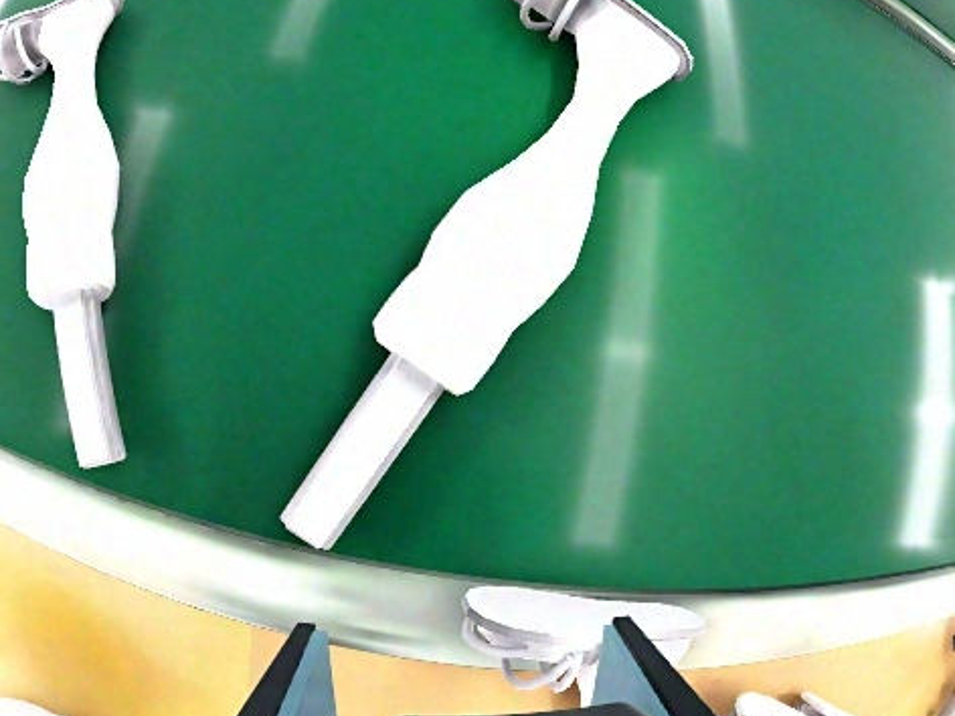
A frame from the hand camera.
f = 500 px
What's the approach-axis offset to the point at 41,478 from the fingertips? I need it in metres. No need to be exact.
0.07 m
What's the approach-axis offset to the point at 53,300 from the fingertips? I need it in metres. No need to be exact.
0.05 m
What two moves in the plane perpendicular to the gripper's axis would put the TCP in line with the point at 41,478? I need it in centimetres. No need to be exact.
Left 18 cm, up 2 cm
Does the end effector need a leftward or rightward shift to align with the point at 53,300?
Left
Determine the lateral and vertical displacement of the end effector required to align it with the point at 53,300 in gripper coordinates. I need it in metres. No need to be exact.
Left 0.15 m, up 0.09 m
